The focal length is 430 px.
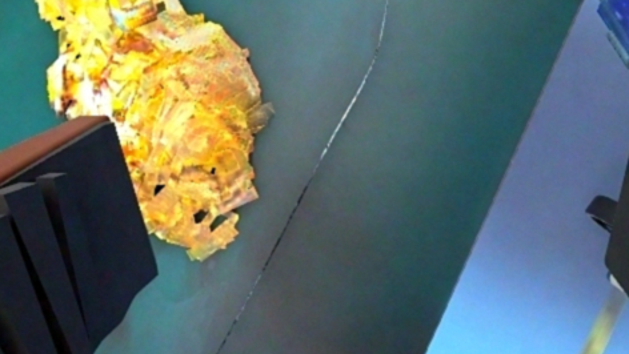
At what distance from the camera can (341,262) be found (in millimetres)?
187

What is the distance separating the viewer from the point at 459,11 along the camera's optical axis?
16.3 centimetres

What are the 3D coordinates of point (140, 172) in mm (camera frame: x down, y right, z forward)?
(-4, -66, 186)

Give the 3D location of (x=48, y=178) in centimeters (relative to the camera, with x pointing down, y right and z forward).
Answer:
(0.0, -2.7, 5.1)

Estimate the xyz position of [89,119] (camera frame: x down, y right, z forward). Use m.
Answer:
(-0.009, -0.030, 0.065)

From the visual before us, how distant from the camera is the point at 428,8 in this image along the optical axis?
165mm

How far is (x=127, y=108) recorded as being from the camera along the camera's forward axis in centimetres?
18.1

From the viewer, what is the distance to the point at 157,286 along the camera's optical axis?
20.2 cm

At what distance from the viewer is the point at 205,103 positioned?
0.577 ft

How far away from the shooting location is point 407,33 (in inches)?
6.62

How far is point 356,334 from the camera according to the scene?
0.190m

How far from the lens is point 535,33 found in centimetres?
15.9
